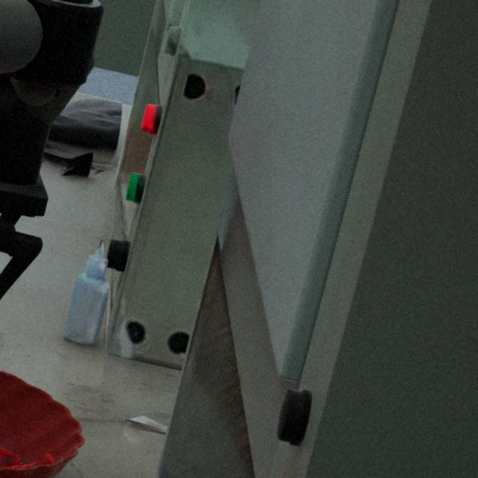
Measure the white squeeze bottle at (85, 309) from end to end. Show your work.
Actual span ≈ 6.3 cm
Endpoints: (78, 342), (94, 275)
Apparent span = sqrt((94 - 78)^2 + (342 - 275)^2) = 69 px
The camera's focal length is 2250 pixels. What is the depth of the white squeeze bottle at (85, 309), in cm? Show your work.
Distance from the camera = focal length * actual span / apparent span = 2250 * 6.3 / 69 = 205.4 cm
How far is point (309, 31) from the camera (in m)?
1.248
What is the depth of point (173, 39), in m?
1.991
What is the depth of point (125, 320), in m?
2.024
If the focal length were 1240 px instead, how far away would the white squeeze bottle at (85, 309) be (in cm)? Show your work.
Distance from the camera = focal length * actual span / apparent span = 1240 * 6.3 / 69 = 113.2 cm
